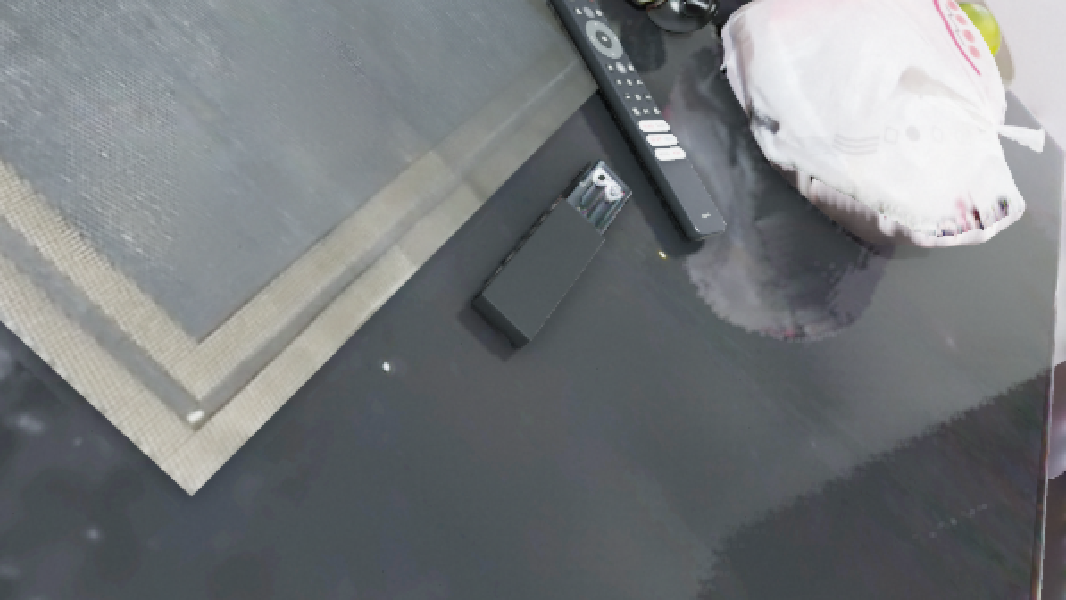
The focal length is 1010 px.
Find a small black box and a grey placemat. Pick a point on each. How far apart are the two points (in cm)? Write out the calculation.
Small black box: at (534, 261), depth ≈ 52.6 cm
Grey placemat: at (174, 193), depth ≈ 42.2 cm
Offset across the image ≈ 14.5 cm
Depth offset = 52.6 − 42.2 = 10.4 cm
Straight-line distance = √(offset across the image² + depth offset²) = √(14.5² + 10.4²) = 17.8 cm
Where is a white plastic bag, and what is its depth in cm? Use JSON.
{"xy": [906, 66], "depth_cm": 74.0}
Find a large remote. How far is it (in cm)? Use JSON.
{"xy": [616, 66], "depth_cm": 68.5}
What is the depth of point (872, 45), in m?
0.74
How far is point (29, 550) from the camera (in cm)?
31.9
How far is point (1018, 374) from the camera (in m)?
0.88
